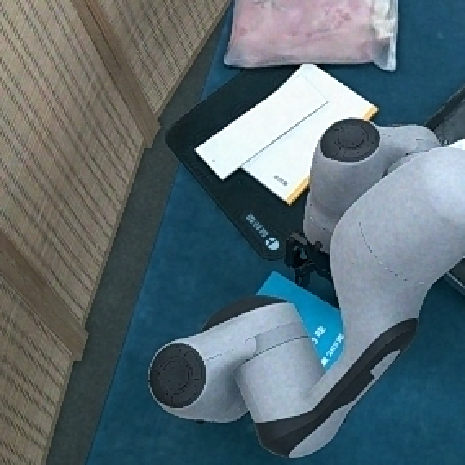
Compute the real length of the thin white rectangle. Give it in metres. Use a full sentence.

From one end to the other, the thin white rectangle is roughly 0.21 m.

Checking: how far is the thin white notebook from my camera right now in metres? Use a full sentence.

The distance between the lens and the thin white notebook is 1.65 m.

